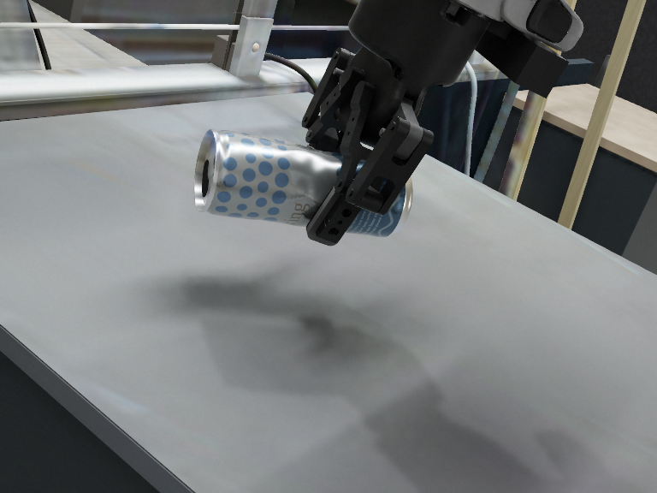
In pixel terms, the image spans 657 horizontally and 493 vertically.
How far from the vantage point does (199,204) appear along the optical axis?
0.592 metres

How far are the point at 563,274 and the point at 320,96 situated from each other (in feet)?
1.036

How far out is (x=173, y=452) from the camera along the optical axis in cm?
46.7

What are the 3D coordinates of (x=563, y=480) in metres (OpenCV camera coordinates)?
(0.136, 0.135, 0.544)

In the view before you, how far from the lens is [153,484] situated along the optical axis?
0.463m

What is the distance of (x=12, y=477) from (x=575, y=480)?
0.335 metres

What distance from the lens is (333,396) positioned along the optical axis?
0.552 metres

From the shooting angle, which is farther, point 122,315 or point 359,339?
point 359,339

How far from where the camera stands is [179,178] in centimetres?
77.3

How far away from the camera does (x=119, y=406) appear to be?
48.6 centimetres

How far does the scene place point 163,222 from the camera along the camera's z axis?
69.3 cm

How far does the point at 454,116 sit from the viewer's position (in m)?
1.612

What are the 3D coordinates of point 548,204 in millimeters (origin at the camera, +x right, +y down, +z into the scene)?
(433, -83, 1847)

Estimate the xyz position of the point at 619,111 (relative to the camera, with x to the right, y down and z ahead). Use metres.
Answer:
(0.624, -0.289, 2.010)

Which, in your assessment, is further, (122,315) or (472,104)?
(472,104)

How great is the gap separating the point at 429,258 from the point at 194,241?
0.675 feet

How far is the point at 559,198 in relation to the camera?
1831mm

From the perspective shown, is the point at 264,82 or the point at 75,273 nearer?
the point at 75,273

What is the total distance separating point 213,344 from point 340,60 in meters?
0.209

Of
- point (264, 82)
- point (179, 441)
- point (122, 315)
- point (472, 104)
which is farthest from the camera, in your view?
point (472, 104)

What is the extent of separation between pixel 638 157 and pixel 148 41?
901mm

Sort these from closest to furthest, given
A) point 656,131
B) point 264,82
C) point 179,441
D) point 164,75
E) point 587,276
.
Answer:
point 179,441
point 587,276
point 164,75
point 264,82
point 656,131

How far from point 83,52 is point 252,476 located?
89.3 cm
